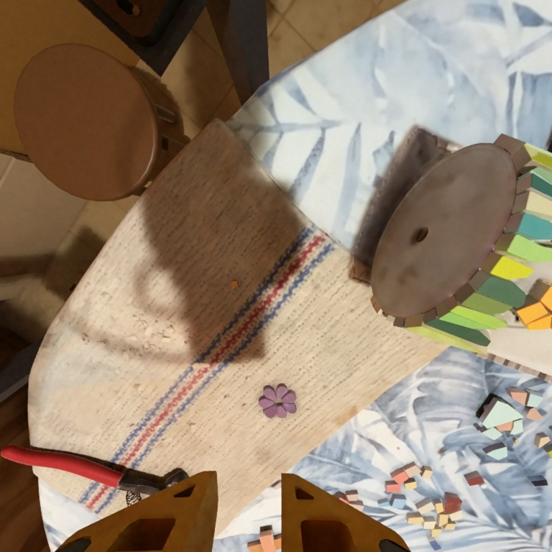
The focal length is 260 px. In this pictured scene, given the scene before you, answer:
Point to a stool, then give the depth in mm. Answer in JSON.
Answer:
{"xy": [94, 135], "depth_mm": 487}

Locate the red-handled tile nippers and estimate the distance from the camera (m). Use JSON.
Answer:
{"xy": [57, 458], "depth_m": 0.255}

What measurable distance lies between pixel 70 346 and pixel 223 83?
939 millimetres

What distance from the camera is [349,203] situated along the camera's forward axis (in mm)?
196

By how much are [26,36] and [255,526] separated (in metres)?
0.982

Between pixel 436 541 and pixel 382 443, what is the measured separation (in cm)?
16.3

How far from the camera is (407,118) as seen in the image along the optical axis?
7.07 inches

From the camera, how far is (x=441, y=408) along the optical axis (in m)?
0.252

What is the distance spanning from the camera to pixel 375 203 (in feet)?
0.643

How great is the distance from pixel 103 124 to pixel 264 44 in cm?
35.6

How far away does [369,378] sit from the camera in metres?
0.238

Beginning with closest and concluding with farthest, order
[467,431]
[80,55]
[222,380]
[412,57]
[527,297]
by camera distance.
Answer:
[527,297] → [412,57] → [222,380] → [467,431] → [80,55]

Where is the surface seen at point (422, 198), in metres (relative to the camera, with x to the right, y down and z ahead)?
(0.092, -0.049, 0.161)

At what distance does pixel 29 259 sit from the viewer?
3.076 ft

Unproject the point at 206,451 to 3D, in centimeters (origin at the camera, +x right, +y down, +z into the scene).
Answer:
(-7.1, 18.0, 26.2)

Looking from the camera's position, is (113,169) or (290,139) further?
(113,169)

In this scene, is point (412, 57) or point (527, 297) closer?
point (527, 297)

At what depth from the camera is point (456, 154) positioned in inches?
5.65

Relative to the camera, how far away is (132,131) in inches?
19.12
